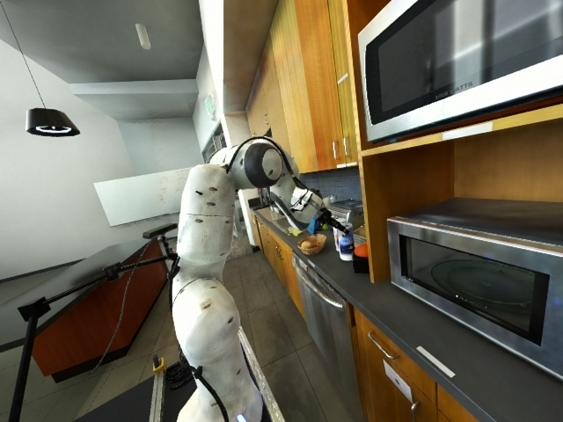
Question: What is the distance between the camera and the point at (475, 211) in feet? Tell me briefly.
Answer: The point at (475, 211) is at a depth of 1.8 ft.

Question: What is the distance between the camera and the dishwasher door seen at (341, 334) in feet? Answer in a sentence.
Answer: The dishwasher door seen at (341, 334) is at a depth of 2.7 ft.

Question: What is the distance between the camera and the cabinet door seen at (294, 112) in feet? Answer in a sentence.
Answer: The cabinet door seen at (294, 112) is at a depth of 4.6 ft.

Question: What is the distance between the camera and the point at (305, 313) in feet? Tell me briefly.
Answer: The point at (305, 313) is at a depth of 4.5 ft.

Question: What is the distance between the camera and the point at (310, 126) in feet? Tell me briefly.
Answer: The point at (310, 126) is at a depth of 4.1 ft.

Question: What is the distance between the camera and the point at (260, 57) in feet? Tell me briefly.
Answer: The point at (260, 57) is at a depth of 5.8 ft.

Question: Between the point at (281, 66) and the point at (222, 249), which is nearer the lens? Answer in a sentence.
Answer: Of the point at (222, 249) and the point at (281, 66), nearest the camera position is the point at (222, 249).

